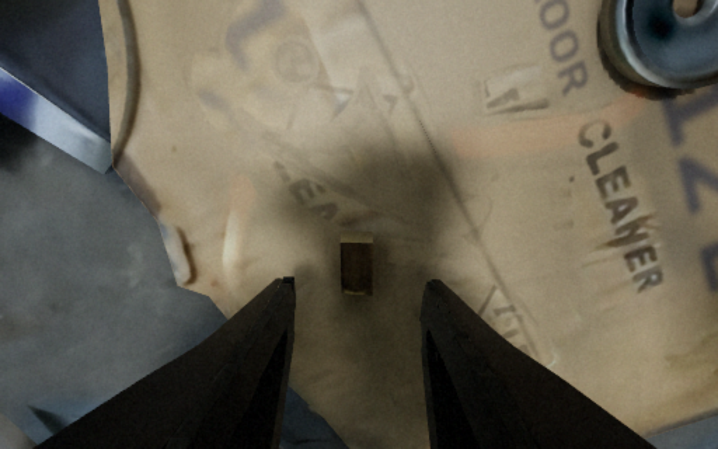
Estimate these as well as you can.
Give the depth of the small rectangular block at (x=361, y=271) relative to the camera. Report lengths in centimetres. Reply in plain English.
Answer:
Relative to the camera, the small rectangular block at (x=361, y=271) sits at a depth of 12 centimetres.
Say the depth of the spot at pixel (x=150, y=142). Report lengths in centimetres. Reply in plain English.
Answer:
From the lens, the spot at pixel (x=150, y=142) is about 11 centimetres away.
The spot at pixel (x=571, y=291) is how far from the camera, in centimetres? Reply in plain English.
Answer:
The camera sees the spot at pixel (x=571, y=291) at a depth of 13 centimetres.
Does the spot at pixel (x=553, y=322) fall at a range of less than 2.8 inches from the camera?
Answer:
No.
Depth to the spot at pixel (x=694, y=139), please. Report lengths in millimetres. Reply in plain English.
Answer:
Along the camera's viewing axis, the spot at pixel (x=694, y=139) is 111 millimetres out.
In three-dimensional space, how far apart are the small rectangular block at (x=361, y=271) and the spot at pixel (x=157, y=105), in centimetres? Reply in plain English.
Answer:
The distance from the small rectangular block at (x=361, y=271) to the spot at pixel (x=157, y=105) is 8 centimetres.
